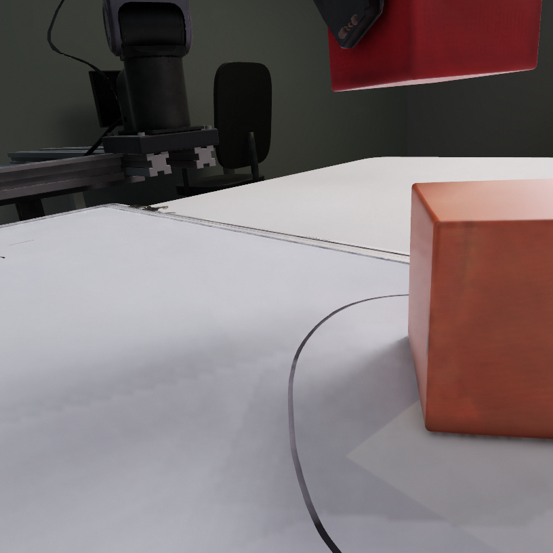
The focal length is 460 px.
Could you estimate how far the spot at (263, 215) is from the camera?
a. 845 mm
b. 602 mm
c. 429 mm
c
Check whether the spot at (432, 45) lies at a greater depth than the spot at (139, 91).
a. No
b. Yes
a
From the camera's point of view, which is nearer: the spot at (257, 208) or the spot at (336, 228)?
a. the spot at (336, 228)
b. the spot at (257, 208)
a
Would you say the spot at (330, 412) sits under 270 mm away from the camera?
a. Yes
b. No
a
